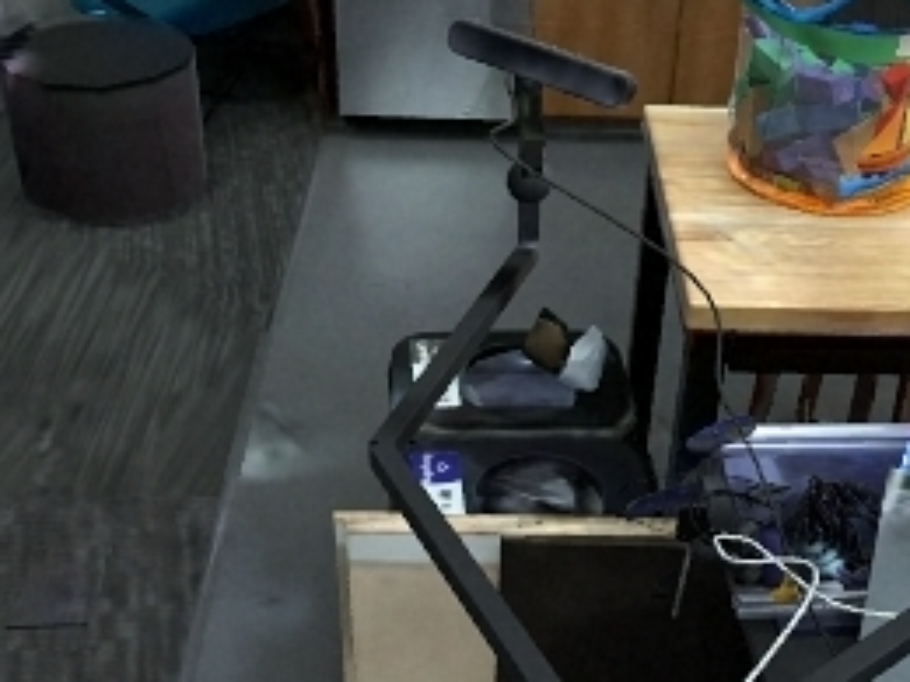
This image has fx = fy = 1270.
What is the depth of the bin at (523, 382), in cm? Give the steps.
Actual span ≈ 22.3 cm
Edge pixels: (493, 408), (597, 326)
Span in the image = √((597 - 493)² + (408 - 326)²) = 132 px
Distance = focal length · actual span / span in the image = 1270 · 22.3 / 132 = 214.6 cm
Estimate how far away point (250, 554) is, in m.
2.554
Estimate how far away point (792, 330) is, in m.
1.603
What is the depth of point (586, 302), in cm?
341.0
